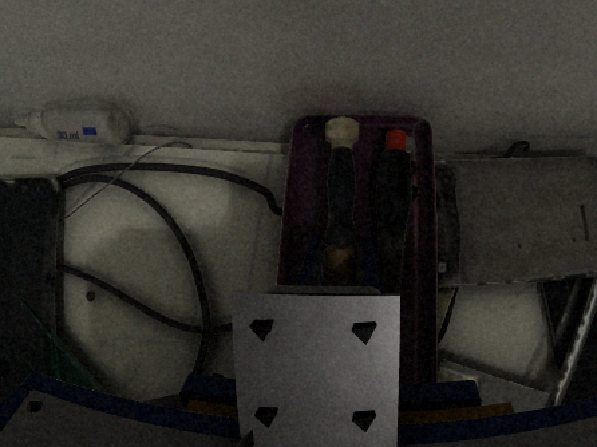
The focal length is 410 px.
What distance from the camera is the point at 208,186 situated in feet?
0.762

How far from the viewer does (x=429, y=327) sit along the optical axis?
178mm

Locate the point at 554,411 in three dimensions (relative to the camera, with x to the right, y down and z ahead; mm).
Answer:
(52, 43, 70)

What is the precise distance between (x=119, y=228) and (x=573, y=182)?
0.863 ft

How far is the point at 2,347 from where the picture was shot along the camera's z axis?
7.97 inches

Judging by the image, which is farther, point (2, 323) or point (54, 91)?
point (54, 91)

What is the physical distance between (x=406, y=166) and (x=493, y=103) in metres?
0.061

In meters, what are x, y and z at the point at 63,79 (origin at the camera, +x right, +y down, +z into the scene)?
(-0.150, -0.082, 0.218)

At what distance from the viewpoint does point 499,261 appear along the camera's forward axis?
186 millimetres

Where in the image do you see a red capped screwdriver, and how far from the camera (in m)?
(392, 208), 0.181 m

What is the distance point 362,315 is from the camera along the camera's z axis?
0.063m

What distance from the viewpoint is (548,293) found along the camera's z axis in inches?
7.28

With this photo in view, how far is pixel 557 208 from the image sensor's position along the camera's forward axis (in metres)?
0.187

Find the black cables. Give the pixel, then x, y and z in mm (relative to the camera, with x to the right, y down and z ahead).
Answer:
(205, 337), at (-48, 59, 203)

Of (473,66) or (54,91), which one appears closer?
(473,66)

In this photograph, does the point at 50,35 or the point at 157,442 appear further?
the point at 50,35

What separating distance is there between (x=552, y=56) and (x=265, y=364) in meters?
0.169

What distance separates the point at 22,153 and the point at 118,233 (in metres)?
0.119

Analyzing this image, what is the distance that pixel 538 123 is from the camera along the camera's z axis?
0.661 ft
